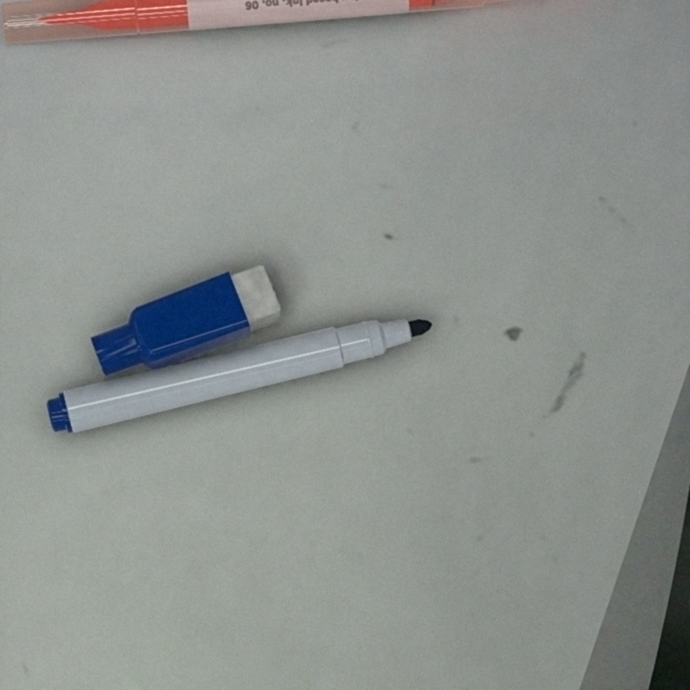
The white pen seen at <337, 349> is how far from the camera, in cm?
~56.6 cm
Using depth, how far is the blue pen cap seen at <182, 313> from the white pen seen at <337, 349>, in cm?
~3.5 cm
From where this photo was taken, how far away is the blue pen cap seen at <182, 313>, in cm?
~56.2 cm
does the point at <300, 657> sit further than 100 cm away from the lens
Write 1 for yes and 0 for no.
0
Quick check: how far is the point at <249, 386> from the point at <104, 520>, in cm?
~4.3 cm
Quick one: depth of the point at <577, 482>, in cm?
~56.9 cm
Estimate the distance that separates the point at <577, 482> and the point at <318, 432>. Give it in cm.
~5.8 cm
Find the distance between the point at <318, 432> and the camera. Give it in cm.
~57.1 cm
